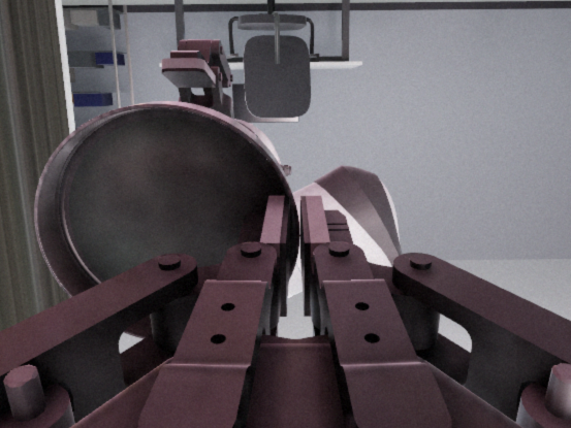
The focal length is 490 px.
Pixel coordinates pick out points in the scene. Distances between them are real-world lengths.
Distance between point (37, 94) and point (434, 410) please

They're about 1457 mm apart.

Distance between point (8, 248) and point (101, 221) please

They're about 1202 mm apart.

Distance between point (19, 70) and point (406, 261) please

They're about 1359 mm apart.

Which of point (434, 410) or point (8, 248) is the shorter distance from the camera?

Point (434, 410) is closest.

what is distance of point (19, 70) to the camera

Looks like 1223 mm.

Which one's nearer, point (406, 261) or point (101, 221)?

Closer: point (406, 261)

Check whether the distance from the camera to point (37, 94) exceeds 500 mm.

yep

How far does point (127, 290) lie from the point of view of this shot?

Its depth is about 103 mm.

